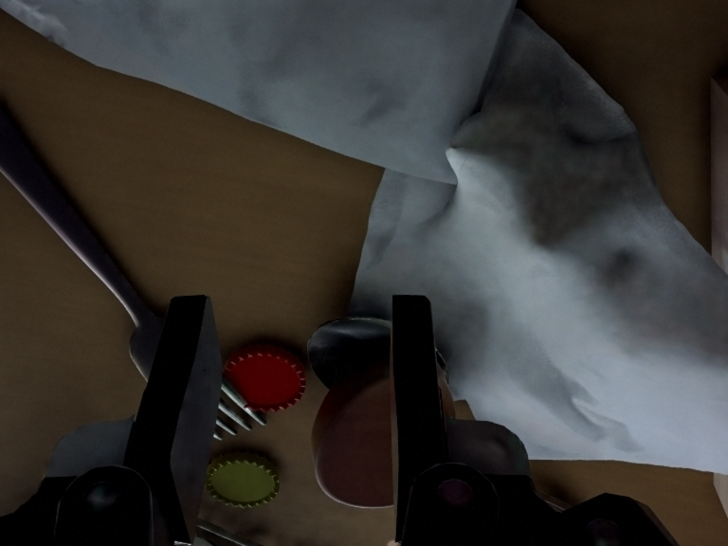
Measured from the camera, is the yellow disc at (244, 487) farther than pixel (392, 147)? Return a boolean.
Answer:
True
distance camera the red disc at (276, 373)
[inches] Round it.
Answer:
12 inches
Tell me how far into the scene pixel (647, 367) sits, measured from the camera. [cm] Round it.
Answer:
24 centimeters
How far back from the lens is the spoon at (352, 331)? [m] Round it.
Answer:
0.29 meters
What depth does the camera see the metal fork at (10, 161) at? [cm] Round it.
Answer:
26 centimeters
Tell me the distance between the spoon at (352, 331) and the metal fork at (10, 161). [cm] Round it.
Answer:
13 centimeters
